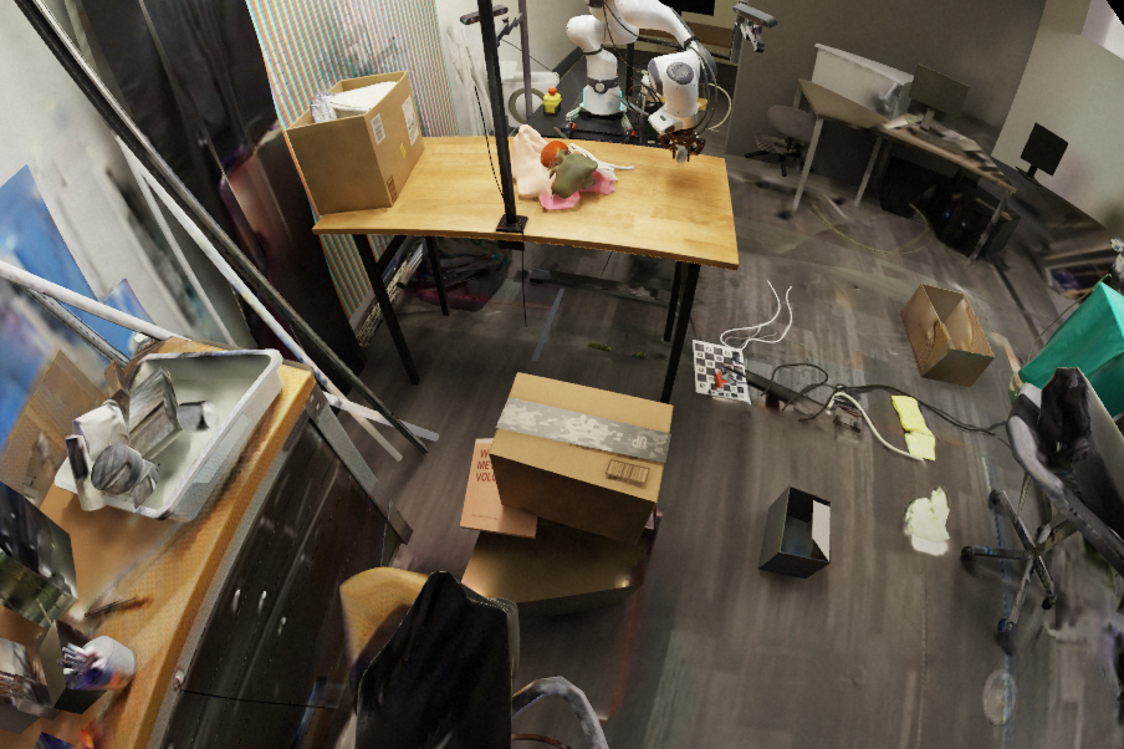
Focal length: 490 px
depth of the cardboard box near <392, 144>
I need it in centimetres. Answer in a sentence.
The range from the camera to the cardboard box near <392, 144> is 123.4 centimeters.
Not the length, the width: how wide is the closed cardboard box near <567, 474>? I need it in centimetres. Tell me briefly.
The closed cardboard box near <567, 474> is roughly 32.7 centimeters across.
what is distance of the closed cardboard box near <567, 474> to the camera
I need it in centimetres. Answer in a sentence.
The z-distance from the camera to the closed cardboard box near <567, 474> is 90.8 centimeters.
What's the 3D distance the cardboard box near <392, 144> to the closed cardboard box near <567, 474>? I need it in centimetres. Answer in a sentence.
As the crow flies, the cardboard box near <392, 144> to the closed cardboard box near <567, 474> is 105.9 centimeters.
